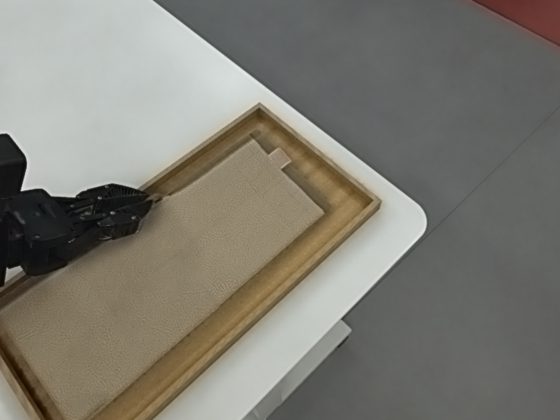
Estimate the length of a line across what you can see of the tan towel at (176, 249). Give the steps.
Physical span ≈ 41.8 cm
Edge pixels: (32, 370), (288, 157)
Span in pixels = √((288 − 32)² + (370 − 157)²) = 333 px
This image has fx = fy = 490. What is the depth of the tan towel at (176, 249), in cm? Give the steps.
Depth = focal length × physical span ÷ span in pixels = 490 × 41.8 ÷ 333 = 61.5 cm
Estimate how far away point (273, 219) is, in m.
0.683
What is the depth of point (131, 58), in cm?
89.6
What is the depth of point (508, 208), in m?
1.634
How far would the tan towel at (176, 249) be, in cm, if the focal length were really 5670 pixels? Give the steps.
Depth = focal length × physical span ÷ span in pixels = 5670 × 41.8 ÷ 333 = 711.7 cm
